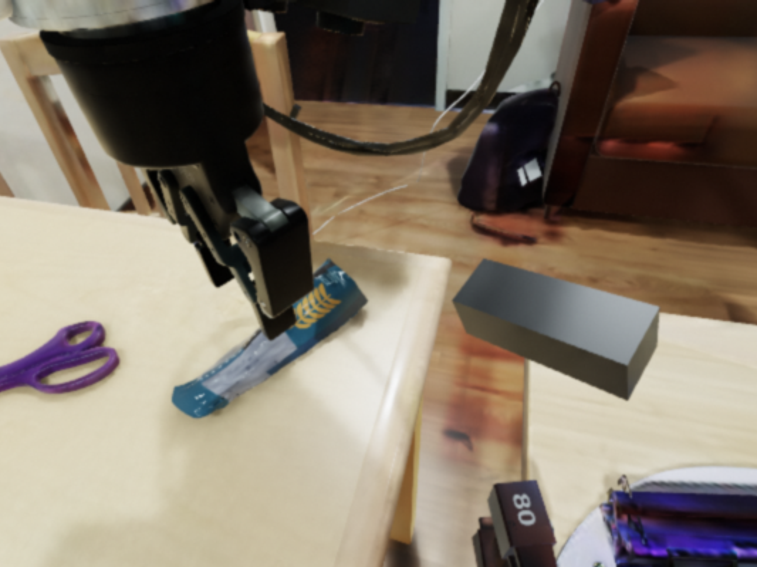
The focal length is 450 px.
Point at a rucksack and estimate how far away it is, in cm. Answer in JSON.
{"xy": [529, 122], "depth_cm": 150.0}
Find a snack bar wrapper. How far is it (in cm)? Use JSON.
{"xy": [237, 368], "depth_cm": 32.1}
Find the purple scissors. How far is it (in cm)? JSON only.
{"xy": [83, 353], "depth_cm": 35.8}
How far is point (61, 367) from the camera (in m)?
0.355
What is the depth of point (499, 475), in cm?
101.5
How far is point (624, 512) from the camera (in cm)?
21.2
